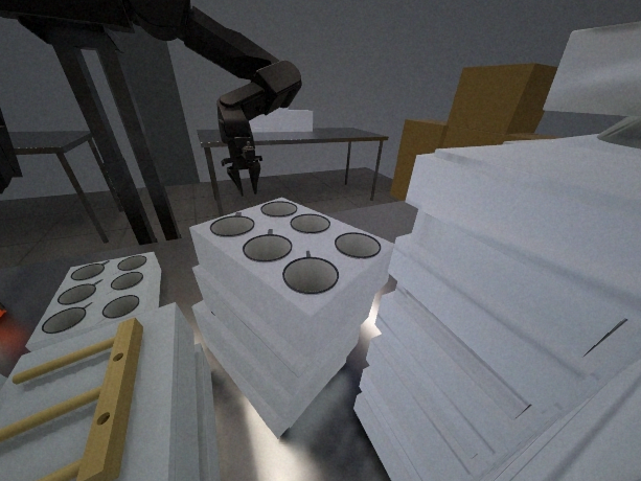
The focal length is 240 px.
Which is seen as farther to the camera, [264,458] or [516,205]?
[264,458]

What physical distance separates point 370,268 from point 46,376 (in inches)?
12.94

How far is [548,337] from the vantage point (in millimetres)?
113

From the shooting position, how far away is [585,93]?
0.171 meters

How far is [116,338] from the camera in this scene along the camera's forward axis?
23.2 centimetres

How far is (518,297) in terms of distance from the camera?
0.402 ft

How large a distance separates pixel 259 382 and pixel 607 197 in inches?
12.42

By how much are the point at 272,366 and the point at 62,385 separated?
0.190 m

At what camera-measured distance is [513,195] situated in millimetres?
110

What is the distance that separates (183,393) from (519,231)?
0.297 meters

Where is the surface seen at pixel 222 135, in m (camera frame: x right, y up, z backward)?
(-0.260, 0.277, -0.633)

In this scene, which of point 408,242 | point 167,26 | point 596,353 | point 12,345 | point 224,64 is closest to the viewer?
point 596,353

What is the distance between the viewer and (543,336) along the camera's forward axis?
0.371 feet

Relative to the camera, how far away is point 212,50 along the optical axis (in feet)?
2.230

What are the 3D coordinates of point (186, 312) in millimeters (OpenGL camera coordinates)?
(-271, -146, -479)

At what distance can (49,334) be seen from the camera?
14.20 inches

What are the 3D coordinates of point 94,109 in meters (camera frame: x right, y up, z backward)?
(-0.682, 0.395, -0.725)

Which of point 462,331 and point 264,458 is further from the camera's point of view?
point 264,458

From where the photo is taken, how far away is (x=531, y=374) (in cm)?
11.7

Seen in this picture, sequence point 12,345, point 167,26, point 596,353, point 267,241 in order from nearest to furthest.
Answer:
point 596,353
point 267,241
point 12,345
point 167,26

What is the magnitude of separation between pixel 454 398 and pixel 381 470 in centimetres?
20.8

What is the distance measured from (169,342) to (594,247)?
12.70 inches

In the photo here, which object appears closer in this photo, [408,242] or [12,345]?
[408,242]
